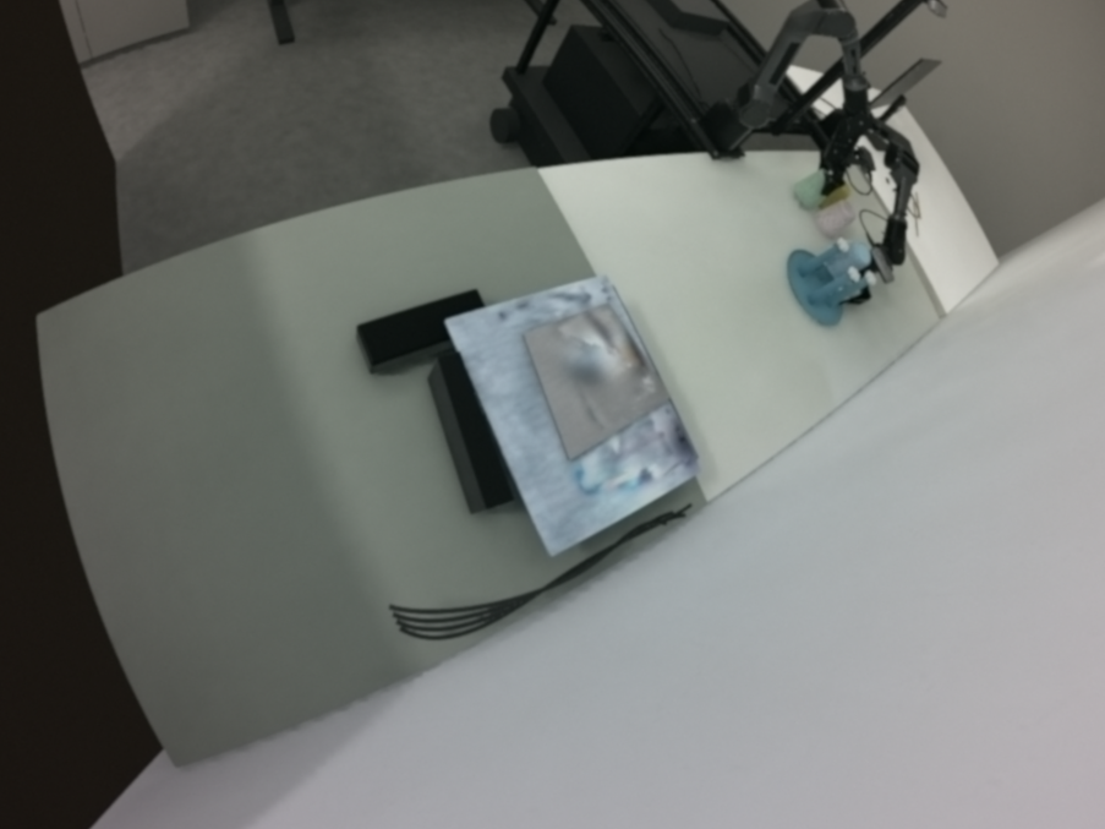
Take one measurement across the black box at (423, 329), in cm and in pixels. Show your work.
Real span ≈ 6.2 cm
Edge pixels: (415, 306), (431, 353)
Apparent span = √((431 - 415)² + (353 - 306)²) = 50 px
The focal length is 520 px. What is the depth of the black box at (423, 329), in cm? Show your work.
Depth = focal length × real span / apparent span = 520 × 6.2 / 50 = 64.5 cm
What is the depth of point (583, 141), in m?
1.562
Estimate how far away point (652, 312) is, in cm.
80.9
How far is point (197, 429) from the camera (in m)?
0.518
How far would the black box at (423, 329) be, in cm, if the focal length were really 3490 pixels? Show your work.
Depth = focal length × real span / apparent span = 3490 × 6.2 / 50 = 432.8 cm
